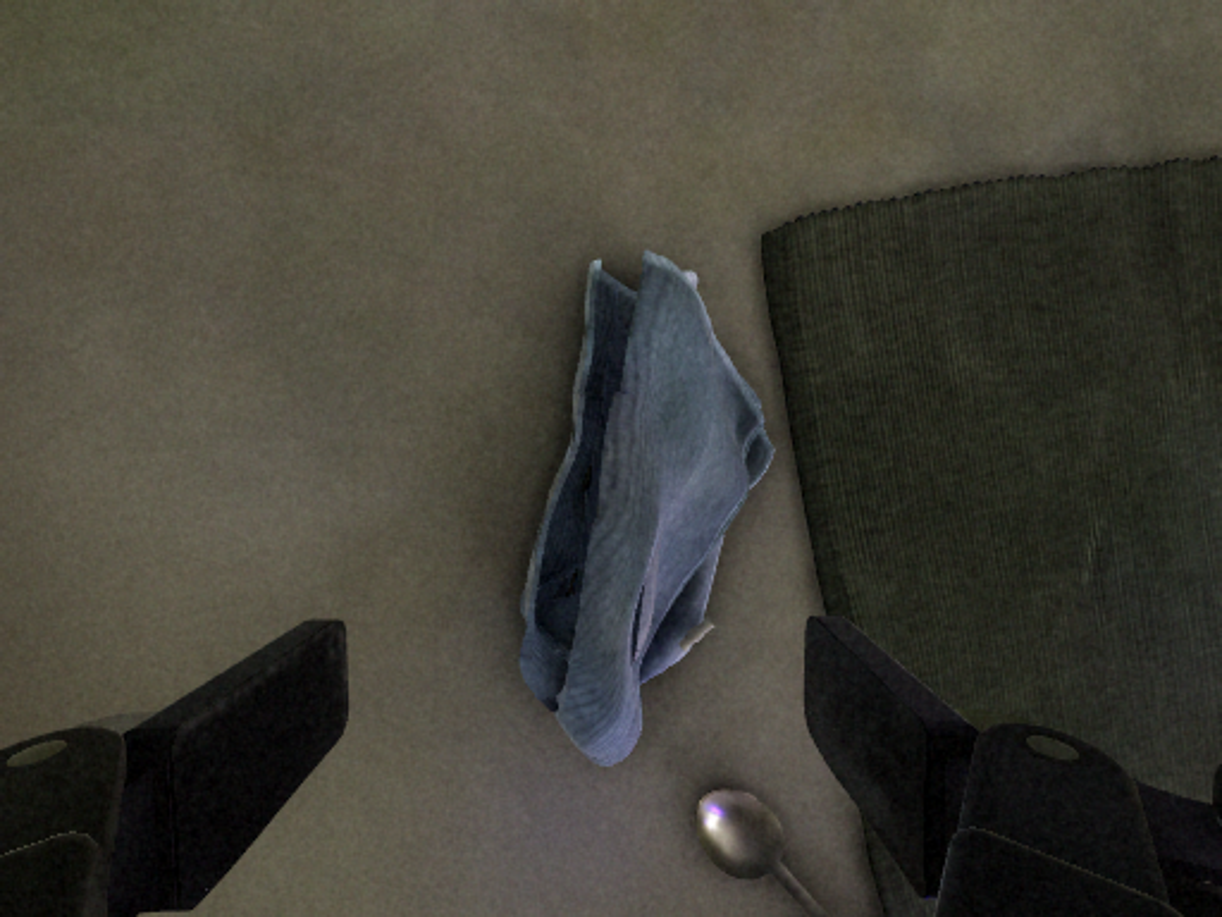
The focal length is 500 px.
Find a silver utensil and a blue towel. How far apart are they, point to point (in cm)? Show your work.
Silver utensil: pixel (741, 820), depth ≈ 21.6 cm
Blue towel: pixel (669, 388), depth ≈ 16.8 cm
Gap in the image plane ≈ 18.2 cm
Depth gap = 21.6 - 16.8 = 4.8 cm
Distance = sqrt(gap in the image plane^2 + depth gap^2) = sqrt(18.2^2 + 4.8^2) = 18.8 cm
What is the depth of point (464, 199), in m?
0.194
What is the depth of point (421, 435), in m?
0.193
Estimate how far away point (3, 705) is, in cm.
17.2
